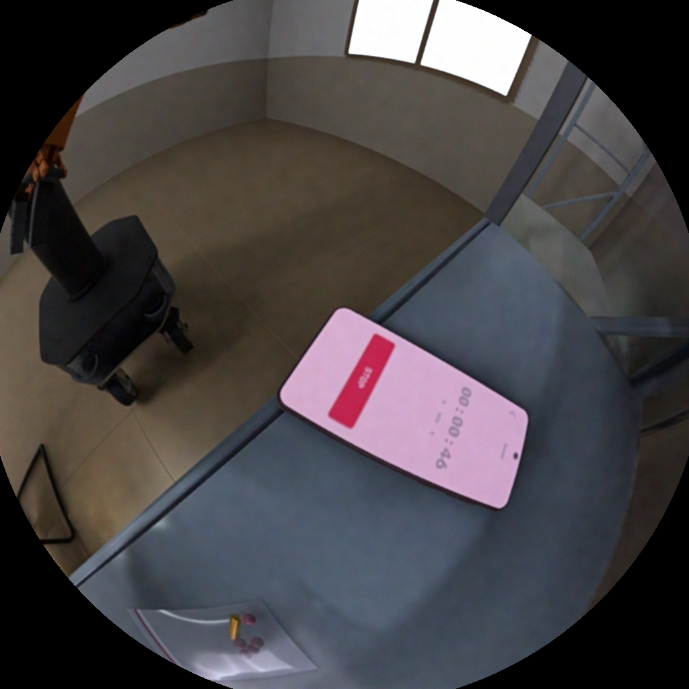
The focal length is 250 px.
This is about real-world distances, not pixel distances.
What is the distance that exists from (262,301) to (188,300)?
323mm

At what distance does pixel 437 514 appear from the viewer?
0.372 feet

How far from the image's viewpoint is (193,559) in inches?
3.22

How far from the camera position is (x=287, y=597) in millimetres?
81

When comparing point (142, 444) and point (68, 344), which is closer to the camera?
point (68, 344)

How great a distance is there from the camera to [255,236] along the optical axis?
108.1 cm

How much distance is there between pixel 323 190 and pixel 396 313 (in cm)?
152.2

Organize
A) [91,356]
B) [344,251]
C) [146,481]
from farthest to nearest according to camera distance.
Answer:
[344,251], [146,481], [91,356]

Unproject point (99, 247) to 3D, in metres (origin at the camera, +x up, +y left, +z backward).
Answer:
(0.307, 0.773, -0.472)

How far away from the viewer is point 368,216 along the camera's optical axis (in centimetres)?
126.6

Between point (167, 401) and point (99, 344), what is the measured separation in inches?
12.05

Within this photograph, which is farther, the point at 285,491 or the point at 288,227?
the point at 288,227

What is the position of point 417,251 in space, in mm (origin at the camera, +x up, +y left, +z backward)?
(475, -375, -1184)

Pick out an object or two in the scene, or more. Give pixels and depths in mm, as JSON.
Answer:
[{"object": "filled zip bag", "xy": [259, 610], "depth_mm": 72}, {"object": "phone", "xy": [466, 422], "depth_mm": 131}]

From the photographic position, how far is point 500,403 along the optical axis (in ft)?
0.460

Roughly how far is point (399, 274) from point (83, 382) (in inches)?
49.73

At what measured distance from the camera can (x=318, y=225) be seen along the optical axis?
3.838ft

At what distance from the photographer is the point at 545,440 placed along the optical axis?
0.141 metres
